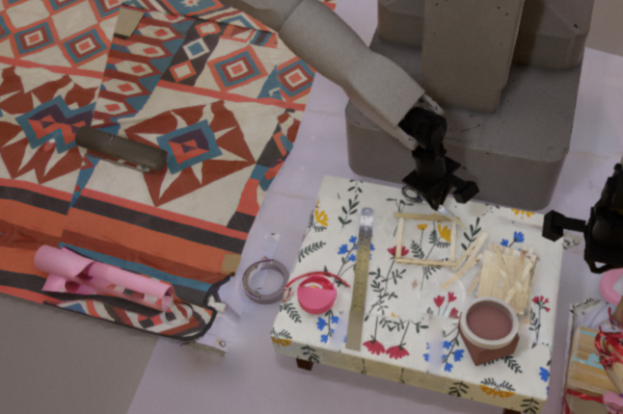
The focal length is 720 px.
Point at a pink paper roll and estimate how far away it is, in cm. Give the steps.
Pixel: (139, 290)
Opposite edges: (33, 264), (174, 288)
Span in pixels = √((174 - 33)² + (288 - 264)²) = 143 px
Actual span ≈ 34.6 cm
Depth = focal length × actual span / span in pixels = 720 × 34.6 / 143 = 174.2 cm
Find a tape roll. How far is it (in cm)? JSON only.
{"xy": [278, 297], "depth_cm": 165.0}
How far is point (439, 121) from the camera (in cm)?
131.8
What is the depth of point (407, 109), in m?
1.309
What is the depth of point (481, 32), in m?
1.445
